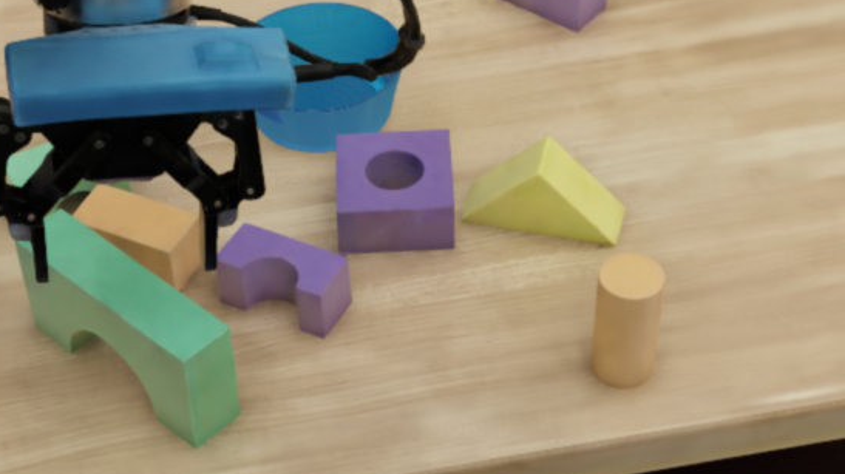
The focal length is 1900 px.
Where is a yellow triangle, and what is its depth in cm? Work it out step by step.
Position in the image: (575, 210)
Endpoints: (482, 176), (616, 198)
Apparent span = sqrt((616 - 482)**2 + (198 - 176)**2) = 136 px
Real span ~ 8.9 cm
Depth = focal length * real span / apparent span = 1900 * 8.9 / 136 = 124.3 cm
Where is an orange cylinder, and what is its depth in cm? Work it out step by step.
Position in the image: (634, 292)
Endpoints: (594, 317), (659, 324)
Apparent span = sqrt((659 - 594)**2 + (324 - 317)**2) = 65 px
Real span ~ 3.7 cm
Depth = focal length * real span / apparent span = 1900 * 3.7 / 65 = 108.2 cm
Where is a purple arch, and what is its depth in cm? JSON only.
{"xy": [311, 287], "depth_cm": 114.9}
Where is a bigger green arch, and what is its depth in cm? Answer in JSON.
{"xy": [145, 321], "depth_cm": 108.2}
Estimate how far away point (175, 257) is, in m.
1.19
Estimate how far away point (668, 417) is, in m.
1.11
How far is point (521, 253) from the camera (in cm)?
121.7
